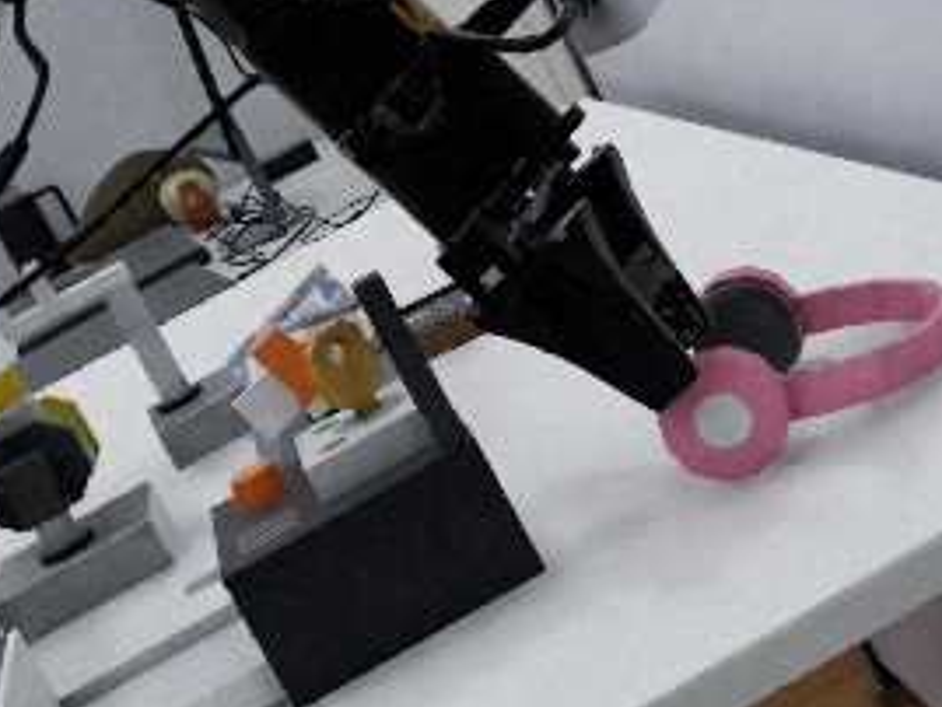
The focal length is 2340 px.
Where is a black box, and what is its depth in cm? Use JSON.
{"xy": [407, 519], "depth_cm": 81.6}
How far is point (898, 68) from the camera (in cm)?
119.6
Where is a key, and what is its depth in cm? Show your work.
Location: (337, 383)
Edge pixels: (322, 329), (370, 414)
Size in pixels = sqrt((370 - 322)^2 + (414 - 329)^2) = 98 px
True size ≈ 3.6 cm
Depth = focal length * true size / size in pixels = 2340 * 3.6 / 98 = 86.0 cm
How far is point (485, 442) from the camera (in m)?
1.038
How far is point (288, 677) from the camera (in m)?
0.813
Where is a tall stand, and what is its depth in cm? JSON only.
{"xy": [201, 435], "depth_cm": 128.2}
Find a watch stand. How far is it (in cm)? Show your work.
Location: (57, 582)
Edge pixels: (7, 434), (102, 604)
Size in pixels = sqrt((102 - 7)^2 + (604 - 434)^2) = 195 px
True size ≈ 9.2 cm
Depth = focal length * true size / size in pixels = 2340 * 9.2 / 195 = 110.4 cm
